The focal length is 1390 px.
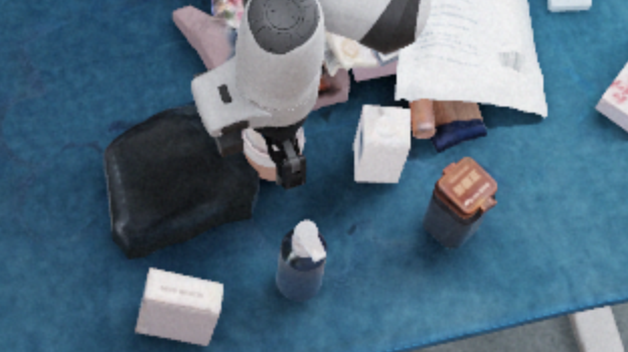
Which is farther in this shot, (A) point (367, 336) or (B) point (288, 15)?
(A) point (367, 336)

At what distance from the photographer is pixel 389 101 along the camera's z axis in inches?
66.62

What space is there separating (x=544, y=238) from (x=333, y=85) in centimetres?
31.0

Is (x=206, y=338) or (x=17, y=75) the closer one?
(x=206, y=338)

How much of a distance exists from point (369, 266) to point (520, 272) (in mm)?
177

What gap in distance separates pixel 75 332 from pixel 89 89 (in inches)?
11.85

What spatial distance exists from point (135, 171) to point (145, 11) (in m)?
0.24

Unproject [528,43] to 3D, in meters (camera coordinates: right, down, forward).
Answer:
(0.265, -0.164, 1.709)

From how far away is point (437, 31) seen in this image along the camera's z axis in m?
1.61

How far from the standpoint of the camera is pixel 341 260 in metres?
1.62

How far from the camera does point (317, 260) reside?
143.8cm

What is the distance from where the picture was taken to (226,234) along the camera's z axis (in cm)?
162.0

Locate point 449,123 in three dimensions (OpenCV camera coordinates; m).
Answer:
(0.164, -0.063, 1.668)

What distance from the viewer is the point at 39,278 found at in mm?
1588

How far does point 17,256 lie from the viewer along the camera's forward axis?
1595 millimetres

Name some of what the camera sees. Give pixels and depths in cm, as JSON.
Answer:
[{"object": "box", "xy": [180, 312], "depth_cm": 150.9}, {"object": "black pouch", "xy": [180, 186], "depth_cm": 158.5}]

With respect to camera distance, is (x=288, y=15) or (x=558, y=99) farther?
(x=558, y=99)

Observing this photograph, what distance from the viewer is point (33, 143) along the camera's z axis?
64.76 inches
